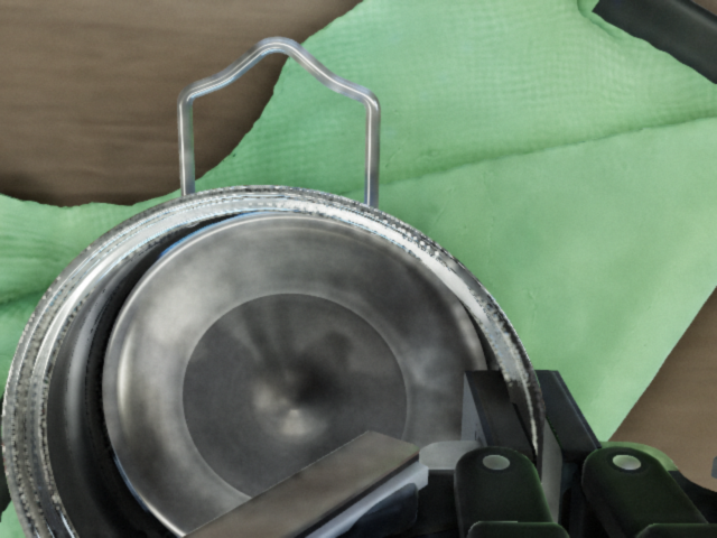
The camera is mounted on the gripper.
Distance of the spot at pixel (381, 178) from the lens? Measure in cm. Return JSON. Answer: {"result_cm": 18.2}
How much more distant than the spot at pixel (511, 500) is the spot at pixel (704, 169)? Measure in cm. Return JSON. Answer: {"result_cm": 6.0}
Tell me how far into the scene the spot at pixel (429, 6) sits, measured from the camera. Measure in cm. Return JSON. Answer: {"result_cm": 17.0}
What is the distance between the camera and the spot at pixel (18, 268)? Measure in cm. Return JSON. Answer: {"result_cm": 18.8}
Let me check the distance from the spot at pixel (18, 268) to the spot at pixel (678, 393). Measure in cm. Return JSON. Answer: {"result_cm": 15.8}
